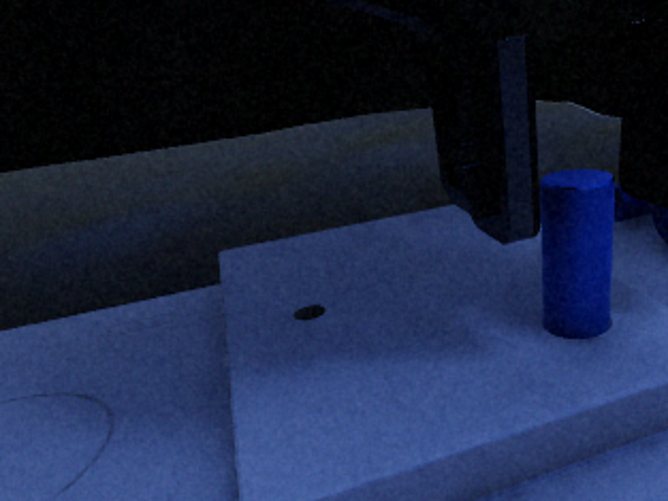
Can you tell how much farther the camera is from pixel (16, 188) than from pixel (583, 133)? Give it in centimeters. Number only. 10.4
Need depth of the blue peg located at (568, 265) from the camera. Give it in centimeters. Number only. 11.9
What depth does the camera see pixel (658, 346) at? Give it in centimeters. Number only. 11.4
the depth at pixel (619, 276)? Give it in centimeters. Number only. 18.1
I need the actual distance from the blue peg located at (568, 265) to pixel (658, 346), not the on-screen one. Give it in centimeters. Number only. 2.7
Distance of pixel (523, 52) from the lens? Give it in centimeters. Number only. 10.0
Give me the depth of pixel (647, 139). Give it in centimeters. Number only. 12.1
